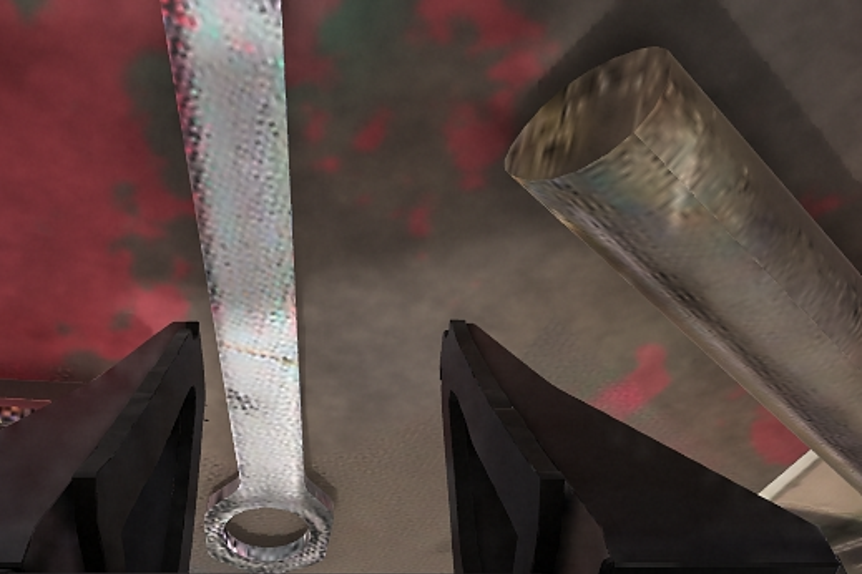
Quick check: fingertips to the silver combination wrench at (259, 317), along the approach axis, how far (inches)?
About 3.0in, forward only.
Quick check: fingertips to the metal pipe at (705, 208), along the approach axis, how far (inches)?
About 1.8in, forward only.
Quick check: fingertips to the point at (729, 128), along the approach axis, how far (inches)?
About 2.2in, forward only.
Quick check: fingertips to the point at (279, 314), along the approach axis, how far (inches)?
About 2.9in, forward only.
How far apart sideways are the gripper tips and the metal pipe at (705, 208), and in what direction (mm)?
About 81mm right.
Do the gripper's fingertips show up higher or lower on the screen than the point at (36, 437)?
In the image, the gripper's fingertips appear higher than the point at (36, 437).
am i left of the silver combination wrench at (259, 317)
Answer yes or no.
no
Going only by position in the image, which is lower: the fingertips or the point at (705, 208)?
In the image, the fingertips appear lower than the point at (705, 208).
